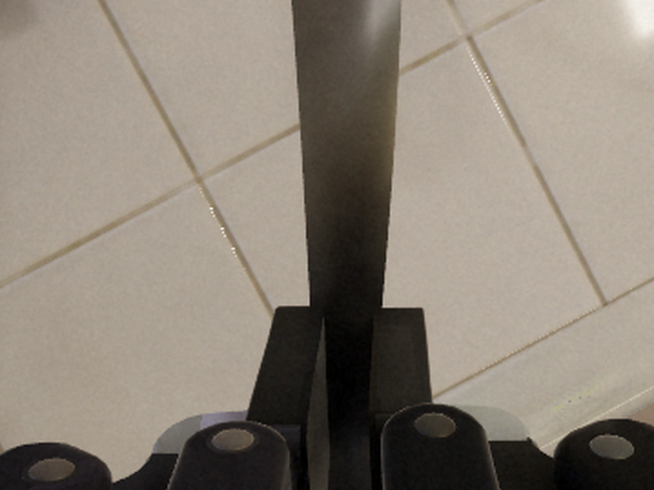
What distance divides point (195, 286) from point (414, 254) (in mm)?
81

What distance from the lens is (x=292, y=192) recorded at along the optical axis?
0.412 meters

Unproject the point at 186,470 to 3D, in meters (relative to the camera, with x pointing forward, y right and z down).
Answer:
(0.118, -0.015, 0.024)

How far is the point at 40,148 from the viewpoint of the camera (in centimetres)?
40.8

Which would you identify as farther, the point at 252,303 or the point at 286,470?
the point at 252,303

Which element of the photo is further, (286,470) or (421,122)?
(421,122)

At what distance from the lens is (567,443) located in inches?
4.62

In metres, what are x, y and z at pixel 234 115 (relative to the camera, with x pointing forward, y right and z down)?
(0.410, -0.034, -0.047)

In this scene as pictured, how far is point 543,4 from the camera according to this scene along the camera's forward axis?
1.351 ft

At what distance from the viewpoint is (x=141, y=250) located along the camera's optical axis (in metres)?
0.411

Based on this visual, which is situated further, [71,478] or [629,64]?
[629,64]

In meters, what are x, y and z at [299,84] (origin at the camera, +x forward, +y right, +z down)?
(0.158, -0.004, -0.022)

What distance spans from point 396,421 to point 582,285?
307mm

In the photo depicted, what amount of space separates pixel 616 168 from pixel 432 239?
0.074 meters

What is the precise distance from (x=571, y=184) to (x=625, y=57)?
51 mm

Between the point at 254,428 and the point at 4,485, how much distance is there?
0.027 metres

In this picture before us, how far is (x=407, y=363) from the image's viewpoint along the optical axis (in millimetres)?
145

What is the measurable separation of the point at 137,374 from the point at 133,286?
0.106ft

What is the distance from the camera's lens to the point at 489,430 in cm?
13.2

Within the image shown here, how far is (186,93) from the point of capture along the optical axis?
409 millimetres

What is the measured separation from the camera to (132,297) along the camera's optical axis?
41.2 cm
